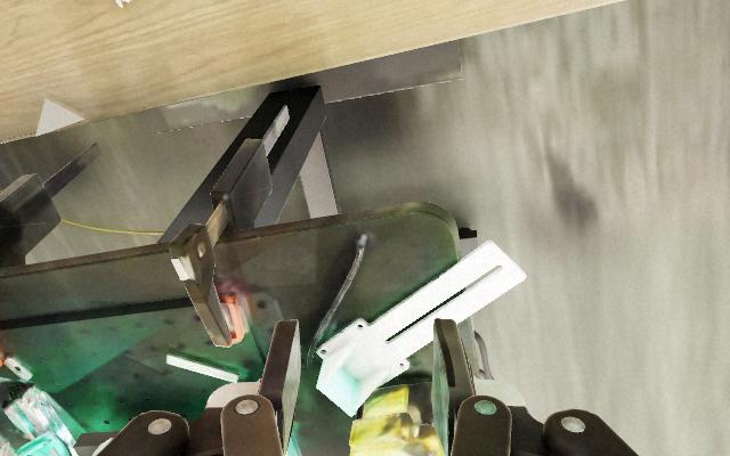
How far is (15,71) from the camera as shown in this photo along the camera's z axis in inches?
25.07

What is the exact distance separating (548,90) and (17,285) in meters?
0.970

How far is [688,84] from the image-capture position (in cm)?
115.2

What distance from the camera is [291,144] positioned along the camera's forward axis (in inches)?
36.43

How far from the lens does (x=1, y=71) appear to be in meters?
0.639

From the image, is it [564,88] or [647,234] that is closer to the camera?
[564,88]

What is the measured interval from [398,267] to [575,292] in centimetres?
105.2

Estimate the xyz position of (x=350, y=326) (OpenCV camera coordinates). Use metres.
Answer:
(-0.011, 0.077, 0.491)

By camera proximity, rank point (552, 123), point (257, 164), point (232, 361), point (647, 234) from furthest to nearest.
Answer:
point (647, 234) > point (552, 123) > point (257, 164) > point (232, 361)

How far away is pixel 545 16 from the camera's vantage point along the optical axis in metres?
0.553

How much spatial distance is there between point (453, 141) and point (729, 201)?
1.848ft

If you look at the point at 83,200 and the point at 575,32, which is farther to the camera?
the point at 83,200

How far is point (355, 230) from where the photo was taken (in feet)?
1.475

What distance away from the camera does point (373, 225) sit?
0.446 meters

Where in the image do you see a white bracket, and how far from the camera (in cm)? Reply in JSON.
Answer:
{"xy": [353, 368], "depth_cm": 50.9}

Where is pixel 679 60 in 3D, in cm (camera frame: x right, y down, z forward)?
(56.5, -30.1, 113.2)

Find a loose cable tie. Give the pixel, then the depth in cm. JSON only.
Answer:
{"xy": [309, 355], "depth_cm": 50.9}

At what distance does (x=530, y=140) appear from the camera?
1.240 m

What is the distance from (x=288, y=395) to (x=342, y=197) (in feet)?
3.921
